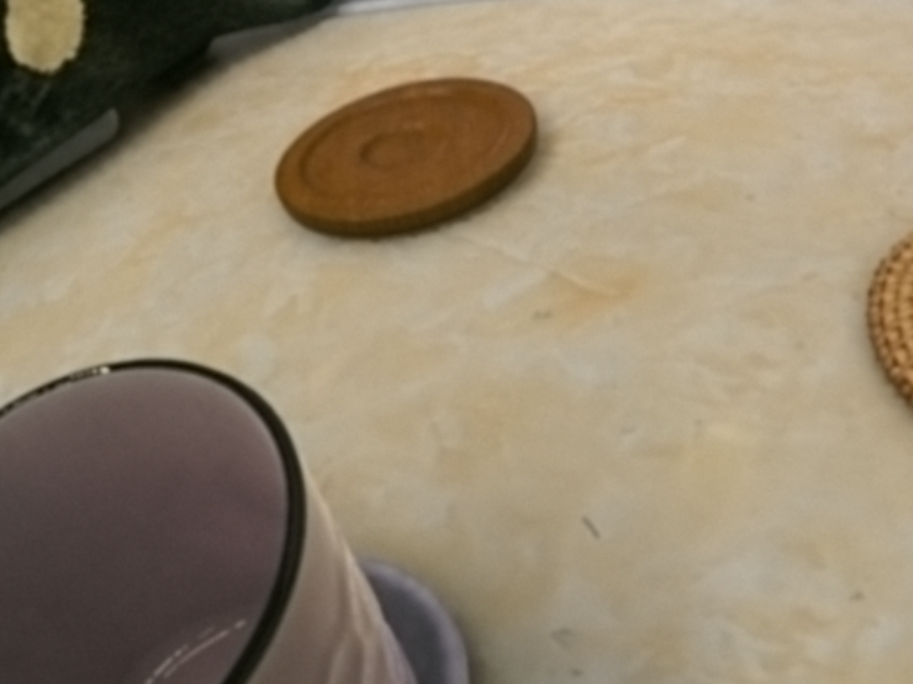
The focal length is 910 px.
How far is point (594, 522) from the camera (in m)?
0.220
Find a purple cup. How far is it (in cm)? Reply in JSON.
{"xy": [220, 652], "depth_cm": 20.7}
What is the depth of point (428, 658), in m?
0.196
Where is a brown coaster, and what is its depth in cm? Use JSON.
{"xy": [366, 166], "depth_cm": 35.7}
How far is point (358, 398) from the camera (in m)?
0.274
